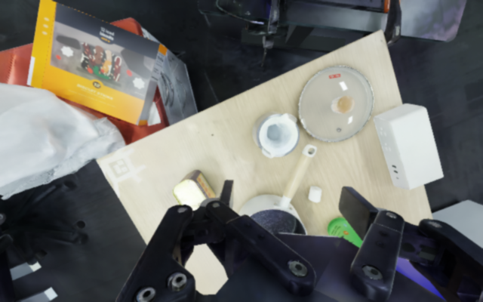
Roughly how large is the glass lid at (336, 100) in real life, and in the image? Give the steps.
Physical span ~ 16.8 cm
Edges: (336, 65), (336, 141)
Span in pixels = 141 - 65 = 76 px
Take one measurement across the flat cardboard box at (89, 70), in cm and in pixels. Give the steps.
Physical span ~ 25.5 cm
Edges: (77, 103), (107, 22)
Span in pixels = sqrt((107 - 77)**2 + (103 - 22)**2) = 86 px
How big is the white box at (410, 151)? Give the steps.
Physical span ~ 18.3 cm
Edges: (397, 106), (421, 185)
Span in pixels = sqrt((421 - 397)**2 + (185 - 106)**2) = 83 px
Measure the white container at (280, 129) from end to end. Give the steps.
Physical span ~ 7.6 cm
Edges: (260, 141), (297, 130)
Span in pixels = sqrt((297 - 260)**2 + (141 - 130)**2) = 39 px
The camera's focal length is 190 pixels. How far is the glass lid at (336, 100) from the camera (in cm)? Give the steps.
Depth = focal length * physical span / span in pixels = 190 * 16.8 / 76 = 42.0 cm
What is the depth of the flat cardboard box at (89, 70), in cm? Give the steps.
Depth = focal length * physical span / span in pixels = 190 * 25.5 / 86 = 56.3 cm
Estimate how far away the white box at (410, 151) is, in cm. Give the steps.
Depth = focal length * physical span / span in pixels = 190 * 18.3 / 83 = 41.9 cm
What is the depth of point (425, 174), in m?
0.415
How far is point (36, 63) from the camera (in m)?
0.564
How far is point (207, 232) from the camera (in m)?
0.107
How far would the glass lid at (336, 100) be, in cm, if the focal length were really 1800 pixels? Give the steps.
Depth = focal length * physical span / span in pixels = 1800 * 16.8 / 76 = 397.9 cm
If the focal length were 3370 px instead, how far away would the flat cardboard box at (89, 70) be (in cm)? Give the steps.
Depth = focal length * physical span / span in pixels = 3370 * 25.5 / 86 = 999.2 cm
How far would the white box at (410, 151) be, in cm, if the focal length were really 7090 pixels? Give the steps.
Depth = focal length * physical span / span in pixels = 7090 * 18.3 / 83 = 1563.2 cm
